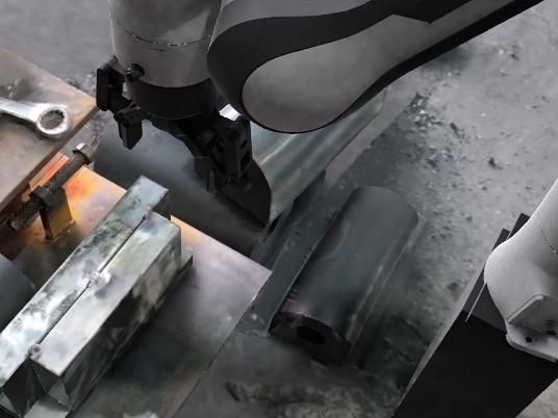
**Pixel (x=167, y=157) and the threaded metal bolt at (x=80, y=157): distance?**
29.5 centimetres

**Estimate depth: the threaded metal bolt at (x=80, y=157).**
92.1 centimetres

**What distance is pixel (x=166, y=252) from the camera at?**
83.9 centimetres

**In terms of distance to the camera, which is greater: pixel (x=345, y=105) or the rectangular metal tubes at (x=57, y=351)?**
the rectangular metal tubes at (x=57, y=351)

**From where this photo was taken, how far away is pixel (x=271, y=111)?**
46.5 centimetres

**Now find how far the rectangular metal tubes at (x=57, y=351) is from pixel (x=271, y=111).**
40.4 centimetres

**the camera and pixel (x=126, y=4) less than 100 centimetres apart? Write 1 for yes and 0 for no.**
1

